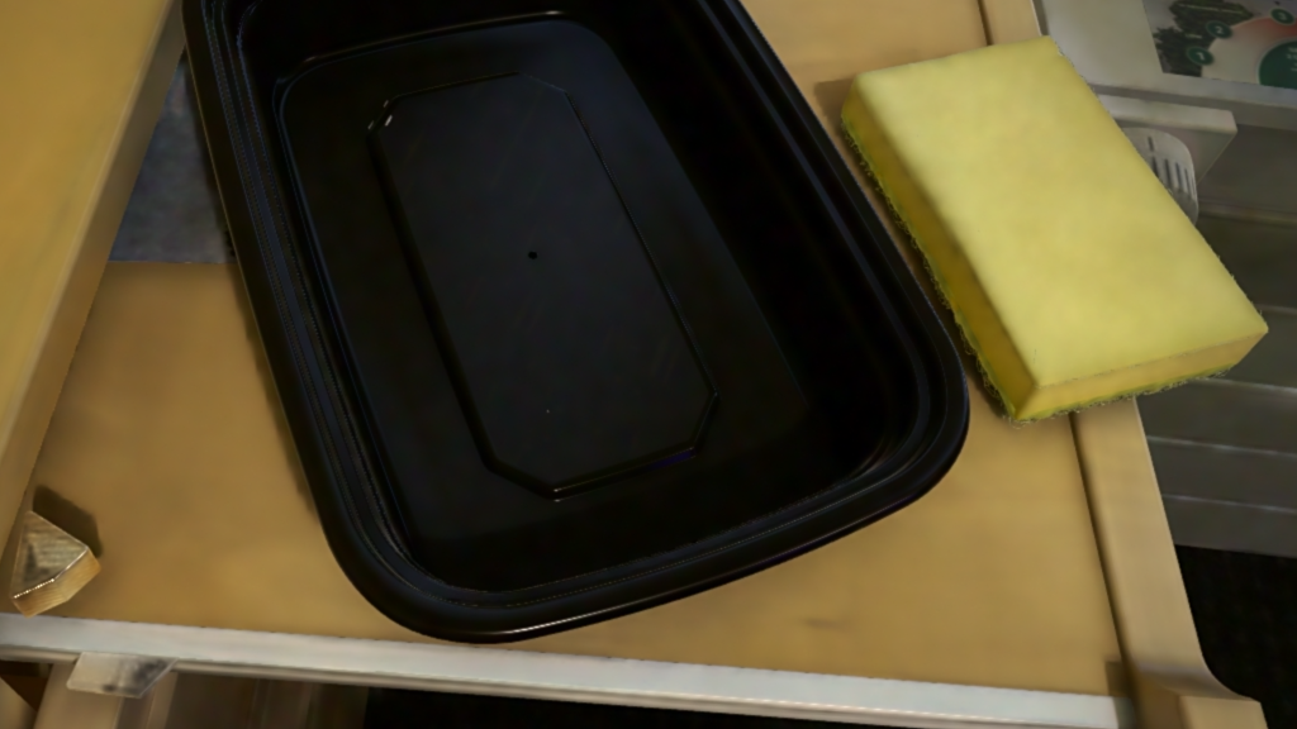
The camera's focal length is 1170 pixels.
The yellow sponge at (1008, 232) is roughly 0.071 m across.
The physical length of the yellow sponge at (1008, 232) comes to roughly 0.116 m.
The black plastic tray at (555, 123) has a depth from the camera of 0.356 m.
